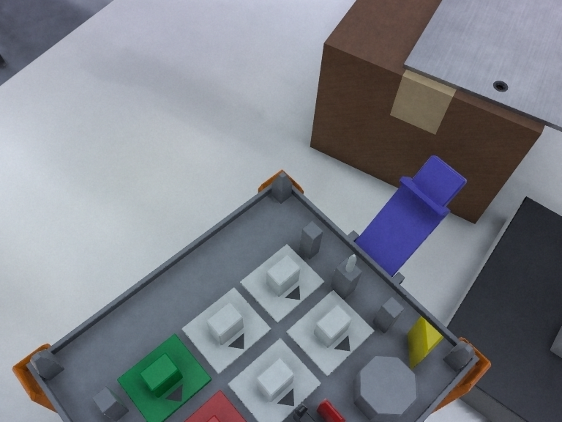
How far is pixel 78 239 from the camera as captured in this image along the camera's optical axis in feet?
1.37

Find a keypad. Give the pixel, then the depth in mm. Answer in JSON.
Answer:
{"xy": [383, 381], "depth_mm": 222}

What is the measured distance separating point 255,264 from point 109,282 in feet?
0.59

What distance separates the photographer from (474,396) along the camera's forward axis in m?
0.35

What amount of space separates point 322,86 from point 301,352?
0.23 meters

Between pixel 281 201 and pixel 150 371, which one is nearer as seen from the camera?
pixel 150 371

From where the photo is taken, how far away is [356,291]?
10.33 inches

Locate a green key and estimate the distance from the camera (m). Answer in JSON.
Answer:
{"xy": [170, 364], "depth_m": 0.224}

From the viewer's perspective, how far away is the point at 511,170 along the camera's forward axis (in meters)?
0.37

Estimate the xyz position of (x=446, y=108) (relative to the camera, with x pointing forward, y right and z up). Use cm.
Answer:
(35.6, 11.3, 7.0)

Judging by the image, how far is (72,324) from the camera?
383 mm

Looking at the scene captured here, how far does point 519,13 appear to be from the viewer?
38.4 centimetres

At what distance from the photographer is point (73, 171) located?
45.0cm

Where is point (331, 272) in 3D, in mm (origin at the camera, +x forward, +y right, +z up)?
(267, 26, -32)

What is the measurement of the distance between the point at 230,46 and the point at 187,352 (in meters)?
0.37

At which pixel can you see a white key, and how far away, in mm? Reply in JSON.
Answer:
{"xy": [326, 327], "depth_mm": 234}

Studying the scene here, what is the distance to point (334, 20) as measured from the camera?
0.56m

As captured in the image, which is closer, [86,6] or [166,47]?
[166,47]

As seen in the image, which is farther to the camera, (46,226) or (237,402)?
(46,226)

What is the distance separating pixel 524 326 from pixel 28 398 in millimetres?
340
